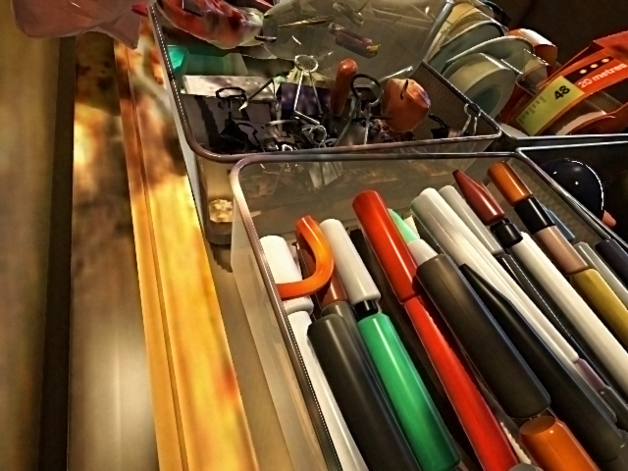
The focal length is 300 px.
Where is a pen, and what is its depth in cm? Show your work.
Location: (469, 313)
Opposite edges: (464, 350), (499, 325)
Span in the image = √((499 - 464)² + (350 - 325)²) = 43 px
Actual span ≈ 1.1 cm
Depth = focal length × actual span / span in the image = 300 × 1.1 / 43 = 7.7 cm
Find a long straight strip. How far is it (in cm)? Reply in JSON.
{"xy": [183, 385], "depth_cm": 8.0}
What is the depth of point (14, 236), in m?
0.085
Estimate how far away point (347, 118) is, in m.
0.180
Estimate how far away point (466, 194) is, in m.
0.127
